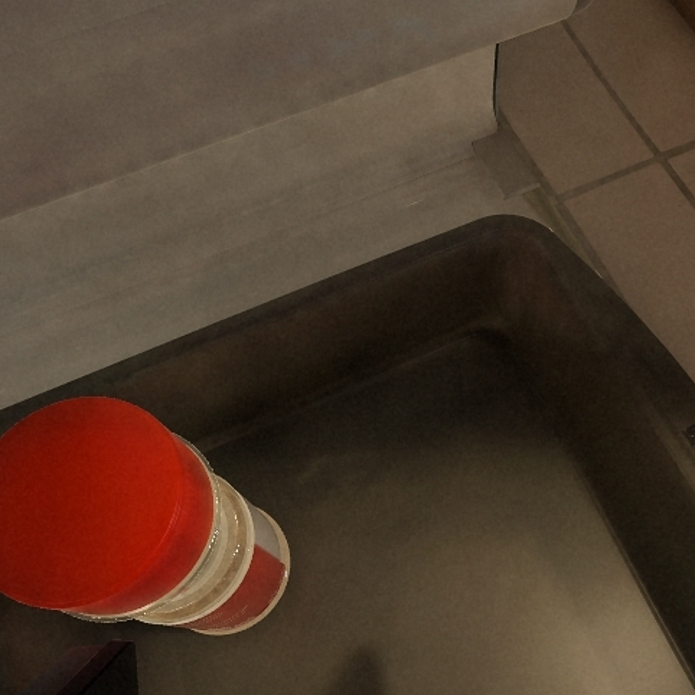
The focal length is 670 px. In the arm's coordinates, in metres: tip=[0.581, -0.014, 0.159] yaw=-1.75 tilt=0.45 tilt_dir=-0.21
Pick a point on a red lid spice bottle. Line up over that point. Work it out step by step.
Red lid spice bottle: at (238, 570)
Going straight down, the gripper lands at: (421, 664)
Error right in the image ≈ -0.051 m
Error up in the image ≈ 0.025 m
Image right, in the arm's axes = (cos(yaw), sin(yaw)) = (cos(-1.75), sin(-1.75)) = (-0.178, -0.984)
Image up, in the arm's axes = (-sin(yaw), cos(yaw)) = (0.984, -0.178)
Move = error right × image right + error up × image up = -0.051 × (-0.178, -0.984) + 0.025 × (0.984, -0.178) = (0.034, 0.046) m
Target = tip + move = (0.581, -0.014) + (0.034, 0.046) = (0.615, 0.032) m
Length of the move = √(0.034² + 0.046²) = 0.057 m
Lined up already (within 0.02 m)? 0.057 ≥ 0.02, so no
